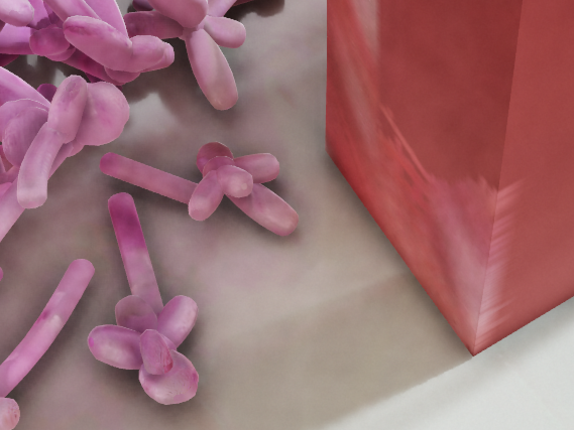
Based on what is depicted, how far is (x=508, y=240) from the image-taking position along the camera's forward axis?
31.3 cm

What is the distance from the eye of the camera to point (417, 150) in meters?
0.32

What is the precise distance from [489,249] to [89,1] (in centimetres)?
12.9

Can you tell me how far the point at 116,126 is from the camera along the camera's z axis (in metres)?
0.34

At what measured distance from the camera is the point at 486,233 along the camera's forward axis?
1.009 ft

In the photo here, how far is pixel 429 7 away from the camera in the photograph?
0.907 feet

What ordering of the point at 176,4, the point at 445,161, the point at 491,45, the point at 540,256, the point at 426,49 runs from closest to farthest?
the point at 491,45, the point at 426,49, the point at 445,161, the point at 540,256, the point at 176,4

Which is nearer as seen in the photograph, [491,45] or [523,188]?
[491,45]

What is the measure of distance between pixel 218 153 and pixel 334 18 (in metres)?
0.06

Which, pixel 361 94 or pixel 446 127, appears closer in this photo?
pixel 446 127

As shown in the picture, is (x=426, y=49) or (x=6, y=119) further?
(x=6, y=119)

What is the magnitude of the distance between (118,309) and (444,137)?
104mm

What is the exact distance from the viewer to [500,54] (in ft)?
0.84

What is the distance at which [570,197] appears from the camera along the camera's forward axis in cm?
31.4

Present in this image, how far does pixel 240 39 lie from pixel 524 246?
0.369ft

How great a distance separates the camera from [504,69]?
0.26 m

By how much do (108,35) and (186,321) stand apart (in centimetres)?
7.8

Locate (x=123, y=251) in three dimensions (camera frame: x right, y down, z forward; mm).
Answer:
(-45, 10, 361)

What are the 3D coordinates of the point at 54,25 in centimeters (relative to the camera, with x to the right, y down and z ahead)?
(-6.5, -5.3, 36.8)

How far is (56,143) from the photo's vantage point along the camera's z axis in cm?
32.7

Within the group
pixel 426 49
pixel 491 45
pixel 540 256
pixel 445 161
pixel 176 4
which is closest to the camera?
pixel 491 45

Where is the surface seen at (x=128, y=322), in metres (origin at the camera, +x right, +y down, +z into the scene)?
(-0.042, 0.029, 0.348)
